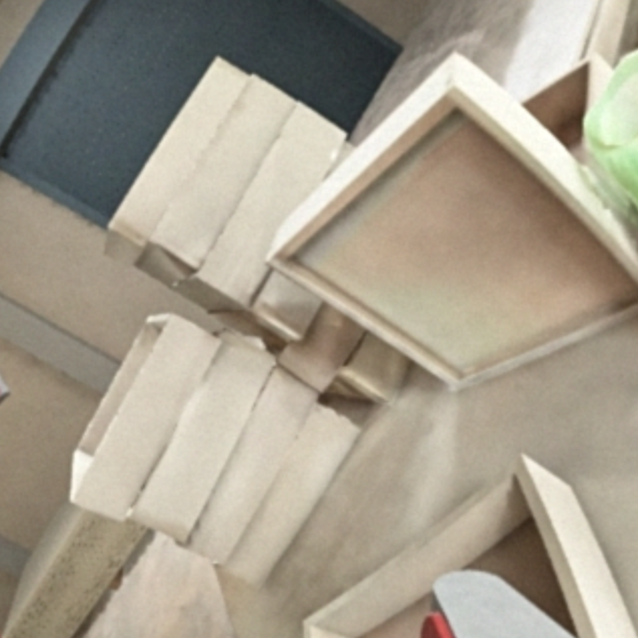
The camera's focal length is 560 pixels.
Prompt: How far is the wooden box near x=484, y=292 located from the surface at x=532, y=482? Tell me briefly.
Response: About 15 cm, straight-line.

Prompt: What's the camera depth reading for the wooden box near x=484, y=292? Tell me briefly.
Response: About 39 cm.

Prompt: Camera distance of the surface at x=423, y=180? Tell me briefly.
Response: Estimated at 33 cm.

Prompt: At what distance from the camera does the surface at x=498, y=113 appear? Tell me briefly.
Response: 28 cm or so.

